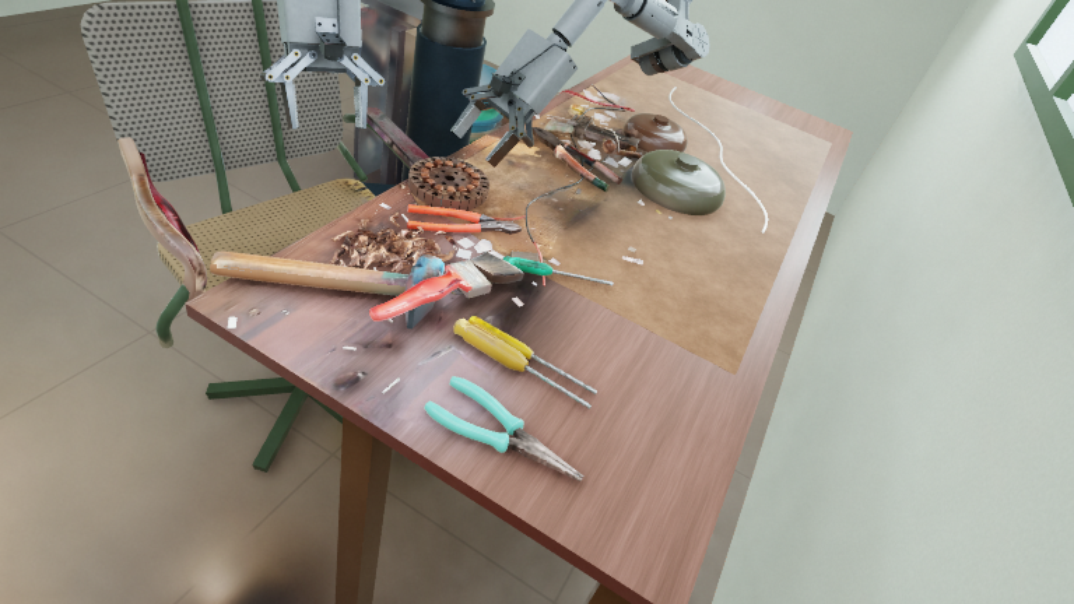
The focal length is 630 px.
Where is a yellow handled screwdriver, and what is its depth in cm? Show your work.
Position in the image: (511, 357)
Endpoints: (454, 323), (590, 406)
Size in the image = sqrt((590 - 454)^2 + (406 - 323)^2) = 159 px
Actual size ≈ 19.0 cm
Distance = focal length * actual size / size in the image = 630 * 19.0 / 159 = 75.3 cm
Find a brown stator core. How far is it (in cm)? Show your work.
Position in the image: (466, 185)
Endpoints: (408, 178), (489, 188)
Size in the image = sqrt((489 - 408)^2 + (188 - 178)^2) = 82 px
Actual size ≈ 12.6 cm
Distance = focal length * actual size / size in the image = 630 * 12.6 / 82 = 96.8 cm
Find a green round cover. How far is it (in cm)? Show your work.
Position in the image: (704, 185)
Endpoints: (633, 166), (724, 197)
Size in the image = sqrt((724 - 633)^2 + (197 - 166)^2) = 96 px
Actual size ≈ 17.3 cm
Distance = focal length * actual size / size in the image = 630 * 17.3 / 96 = 113.5 cm
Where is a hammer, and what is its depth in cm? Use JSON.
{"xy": [351, 274], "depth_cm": 76.8}
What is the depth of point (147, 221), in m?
0.942
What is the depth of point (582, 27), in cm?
95.5
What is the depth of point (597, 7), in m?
0.951
